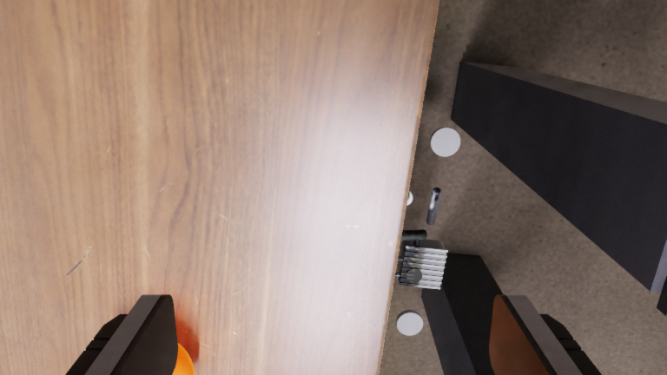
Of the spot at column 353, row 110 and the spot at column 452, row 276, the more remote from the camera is the spot at column 452, row 276.
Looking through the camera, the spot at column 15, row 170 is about 0.420 m away.
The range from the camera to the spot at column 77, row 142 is 0.412 m.
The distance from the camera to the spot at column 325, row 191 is 0.421 m.
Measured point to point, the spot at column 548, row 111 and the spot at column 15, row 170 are 0.624 m apart.
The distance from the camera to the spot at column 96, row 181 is 0.421 m.
